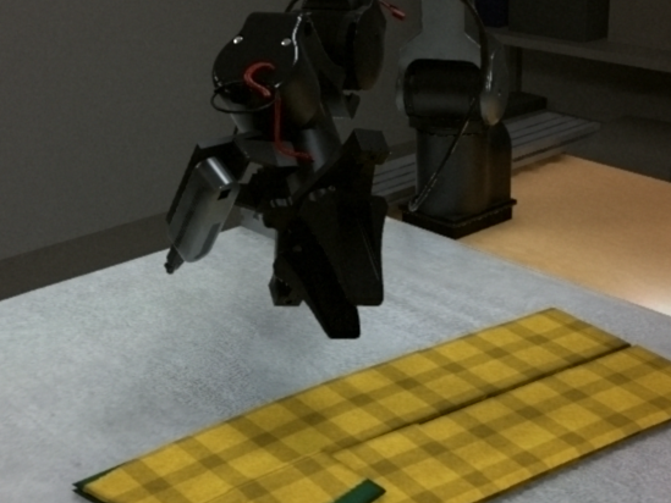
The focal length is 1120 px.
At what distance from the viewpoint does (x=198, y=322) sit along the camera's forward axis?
3.004 ft

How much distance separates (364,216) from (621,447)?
0.725 feet

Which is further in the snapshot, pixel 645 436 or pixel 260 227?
pixel 260 227

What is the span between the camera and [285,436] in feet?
2.396

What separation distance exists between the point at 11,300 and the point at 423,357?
0.376 m

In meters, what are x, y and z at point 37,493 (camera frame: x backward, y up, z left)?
(-0.693, -0.151, 0.186)

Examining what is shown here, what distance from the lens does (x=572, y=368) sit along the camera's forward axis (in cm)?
80.5

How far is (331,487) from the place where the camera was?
0.658m

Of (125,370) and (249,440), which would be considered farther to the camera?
(125,370)

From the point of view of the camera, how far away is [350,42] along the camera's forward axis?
0.791 meters

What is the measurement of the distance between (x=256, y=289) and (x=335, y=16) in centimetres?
27.7

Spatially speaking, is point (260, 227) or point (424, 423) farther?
point (260, 227)

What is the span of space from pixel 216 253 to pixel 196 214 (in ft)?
1.096

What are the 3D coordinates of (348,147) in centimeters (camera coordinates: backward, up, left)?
(-68.3, 6.3, -0.8)

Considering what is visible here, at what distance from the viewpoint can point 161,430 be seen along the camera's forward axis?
2.493 ft

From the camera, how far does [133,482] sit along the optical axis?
68.5cm

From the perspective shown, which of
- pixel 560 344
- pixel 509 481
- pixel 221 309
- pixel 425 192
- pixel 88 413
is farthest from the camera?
pixel 425 192

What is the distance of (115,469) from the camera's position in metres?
0.700

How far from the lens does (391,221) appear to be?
1119 mm

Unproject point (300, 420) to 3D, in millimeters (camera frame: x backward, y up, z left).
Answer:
(-749, -113, 24)

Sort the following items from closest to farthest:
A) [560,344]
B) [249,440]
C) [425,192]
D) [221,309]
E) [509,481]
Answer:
[509,481], [249,440], [560,344], [221,309], [425,192]

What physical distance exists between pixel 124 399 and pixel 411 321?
0.243 m

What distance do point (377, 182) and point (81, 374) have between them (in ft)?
1.438
